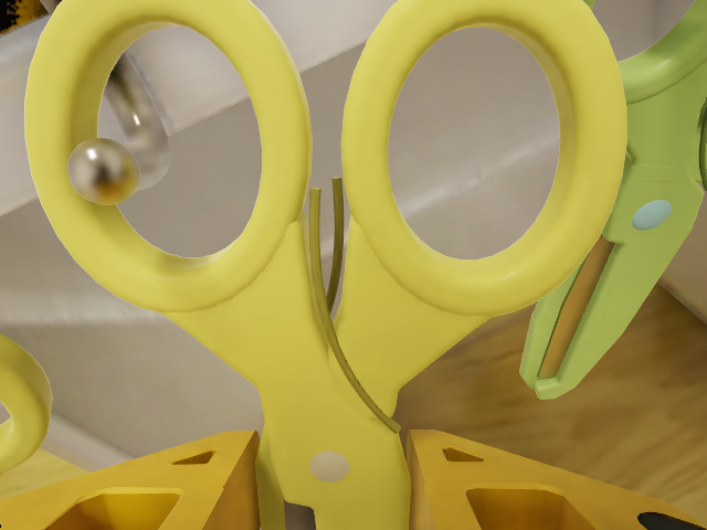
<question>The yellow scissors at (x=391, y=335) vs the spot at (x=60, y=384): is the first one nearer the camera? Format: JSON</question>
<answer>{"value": true}</answer>
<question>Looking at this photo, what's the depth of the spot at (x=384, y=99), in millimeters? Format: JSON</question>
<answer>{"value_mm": 49}</answer>
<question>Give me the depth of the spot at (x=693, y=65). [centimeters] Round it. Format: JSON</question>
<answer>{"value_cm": 8}</answer>
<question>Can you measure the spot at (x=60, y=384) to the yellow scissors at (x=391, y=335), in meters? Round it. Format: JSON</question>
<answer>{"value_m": 0.12}</answer>
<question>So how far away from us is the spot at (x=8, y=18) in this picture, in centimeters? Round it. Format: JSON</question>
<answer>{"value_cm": 6}</answer>
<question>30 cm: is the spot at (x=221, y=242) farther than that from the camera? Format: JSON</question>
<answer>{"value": false}</answer>
